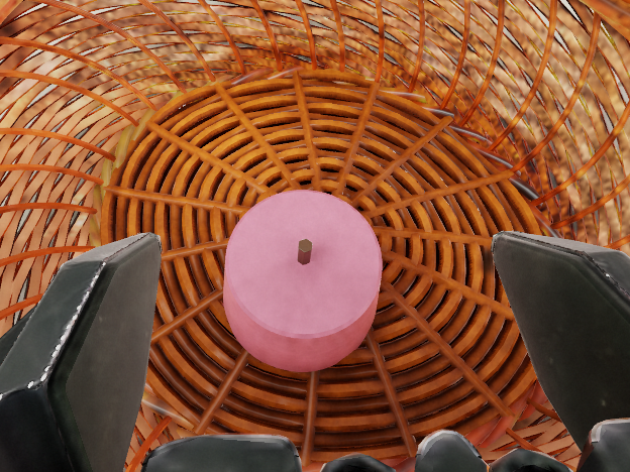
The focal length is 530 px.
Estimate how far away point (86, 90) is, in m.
0.210
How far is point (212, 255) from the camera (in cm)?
19.8
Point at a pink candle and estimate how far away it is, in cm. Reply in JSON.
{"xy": [278, 273], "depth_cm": 15.9}
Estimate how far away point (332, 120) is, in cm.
22.6
